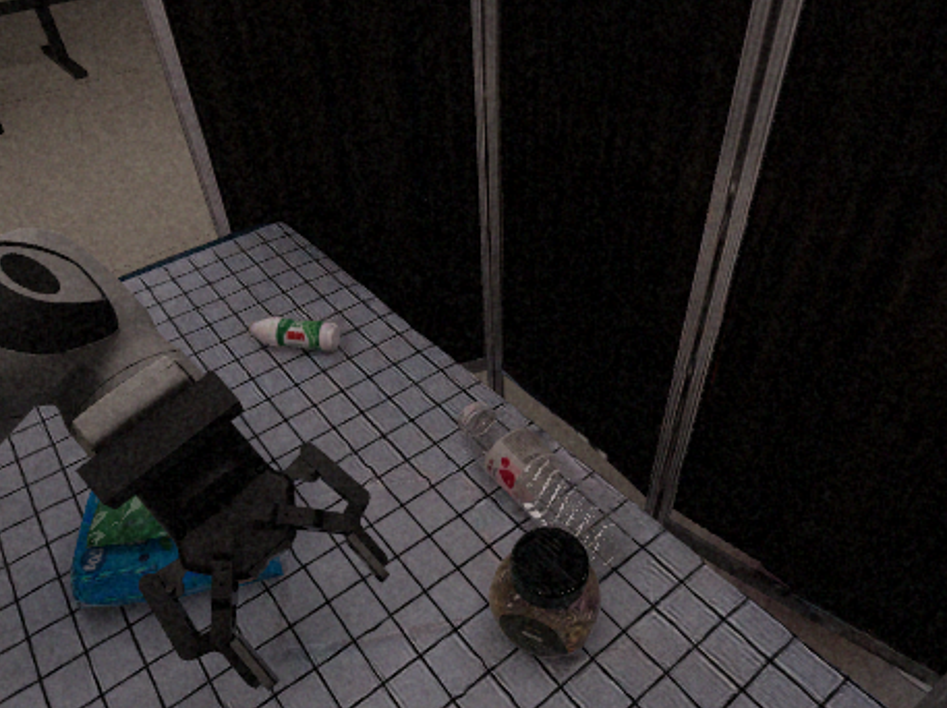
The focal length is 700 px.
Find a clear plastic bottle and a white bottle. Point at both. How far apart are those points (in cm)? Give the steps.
Clear plastic bottle: at (604, 543), depth ≈ 61.3 cm
White bottle: at (303, 336), depth ≈ 89.1 cm
Offset in the image plane ≈ 38.1 cm
Depth offset = 89.1 - 61.3 = 27.8 cm
Straight-line distance = √(offset in the image plane² + depth offset²) = √(38.1² + 27.8²) = 47.2 cm
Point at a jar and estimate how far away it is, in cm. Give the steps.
Position in the image: (560, 624)
Edges: (489, 596), (596, 618)
Size in pixels = √((596 - 489)² + (618 - 596)²) = 109 px
Physical size ≈ 8.9 cm
Depth = focal length × physical size / size in pixels = 700 × 8.9 / 109 = 57.2 cm
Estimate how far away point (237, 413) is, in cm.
43.0
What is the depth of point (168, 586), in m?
0.434
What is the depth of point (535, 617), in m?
0.554
